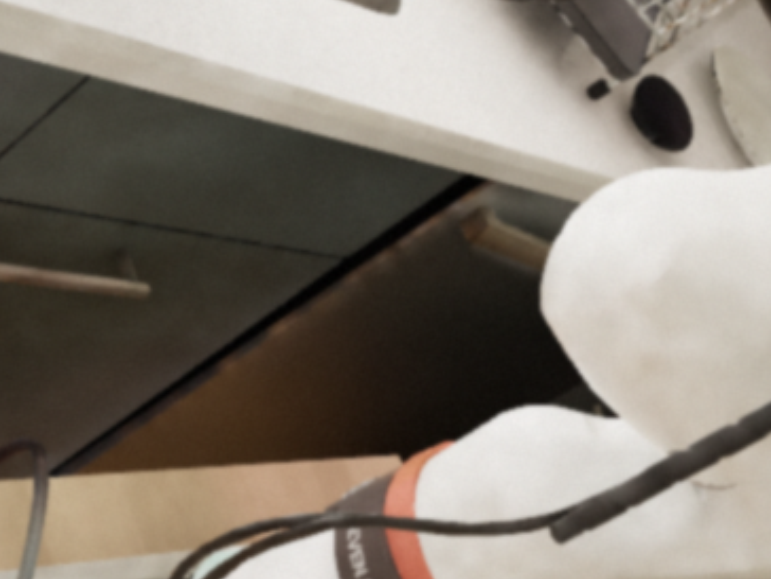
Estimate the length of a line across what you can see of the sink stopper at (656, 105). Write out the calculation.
True size ≈ 7.4 cm
Opposite edges: (643, 78), (679, 152)
Apparent size = sqrt((679 - 643)^2 + (152 - 78)^2) = 82 px
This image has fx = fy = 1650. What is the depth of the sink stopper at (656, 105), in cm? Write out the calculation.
Depth = focal length * true size / apparent size = 1650 * 7.4 / 82 = 148.9 cm
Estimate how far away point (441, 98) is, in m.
1.226
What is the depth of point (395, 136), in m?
1.188
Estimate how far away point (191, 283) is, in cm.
135.4
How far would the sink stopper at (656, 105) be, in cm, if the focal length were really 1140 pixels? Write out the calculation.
Depth = focal length * true size / apparent size = 1140 * 7.4 / 82 = 102.9 cm
